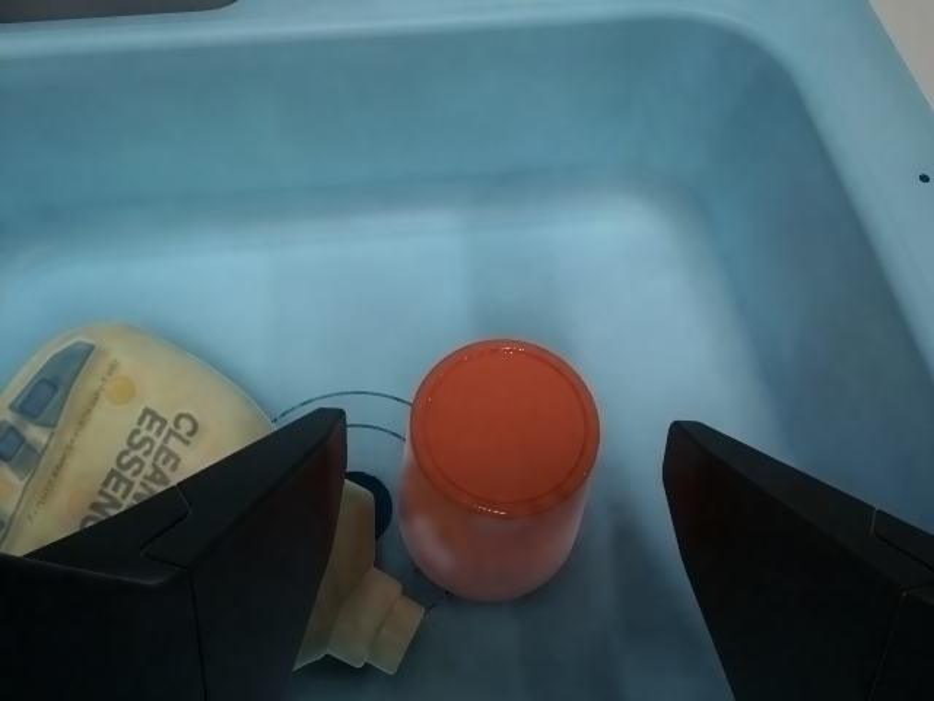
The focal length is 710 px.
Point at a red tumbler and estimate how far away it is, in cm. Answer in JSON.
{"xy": [482, 424], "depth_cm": 11.5}
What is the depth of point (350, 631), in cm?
13.4
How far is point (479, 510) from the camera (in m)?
0.11
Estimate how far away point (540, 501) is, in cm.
10.9
